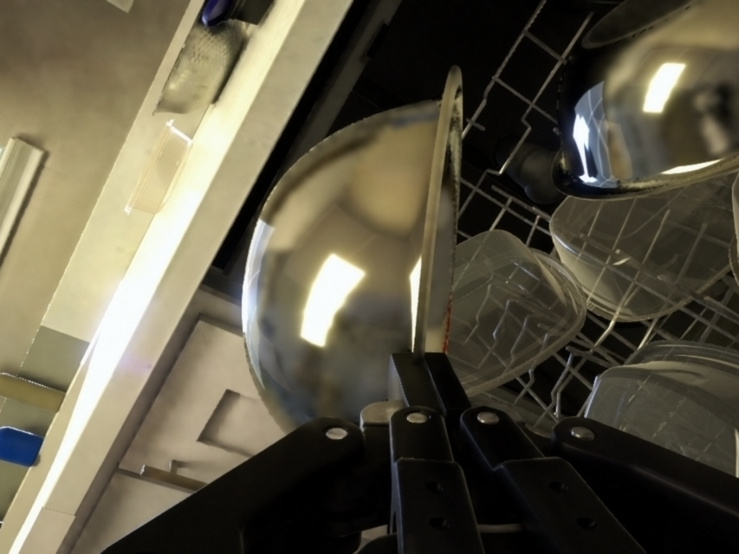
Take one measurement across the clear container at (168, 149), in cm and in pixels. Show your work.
Physical size ≈ 15.9 cm
Opposite edges: (143, 211), (181, 132)
Size in the image = sqrt((181 - 143)^2 + (211 - 132)^2) = 88 px
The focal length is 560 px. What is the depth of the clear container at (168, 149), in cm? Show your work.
Depth = focal length * physical size / size in the image = 560 * 15.9 / 88 = 101.2 cm
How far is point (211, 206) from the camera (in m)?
0.547
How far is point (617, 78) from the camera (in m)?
0.413
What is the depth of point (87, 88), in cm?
107.1
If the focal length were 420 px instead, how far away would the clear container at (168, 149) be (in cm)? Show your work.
Depth = focal length * physical size / size in the image = 420 * 15.9 / 88 = 75.9 cm
